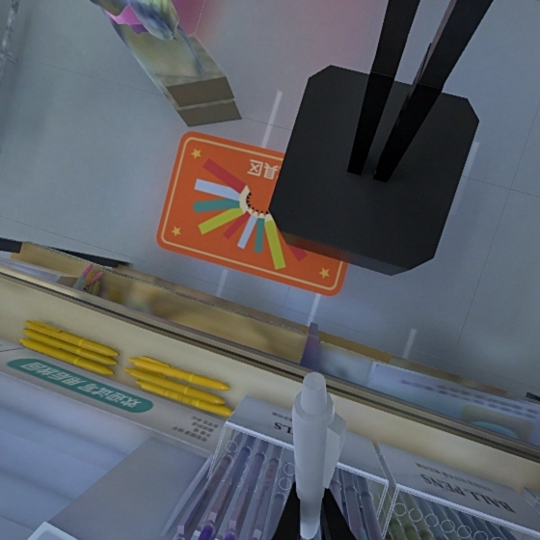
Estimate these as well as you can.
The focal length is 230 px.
how much to nudge the hand left or right for the clear display stand seen at (466, 507)
[inches] -> right 5.9 inches
Looking at the image, is the yellow pen seen at (214, 383) situated on the gripper's left or right? -> left
Tell me whether the jaws would still fall short of the yellow pen seen at (214, 383) once pushed 20 inches along their axis. Yes or no? -> no
how much further forward from the fingertips to the clear display stand seen at (466, 507)
[inches] -> ~3.5 inches
For alignment with the clear display stand seen at (466, 507), how much vertical motion in the tool frame does the gripper need, in inches? -> down 4.5 inches
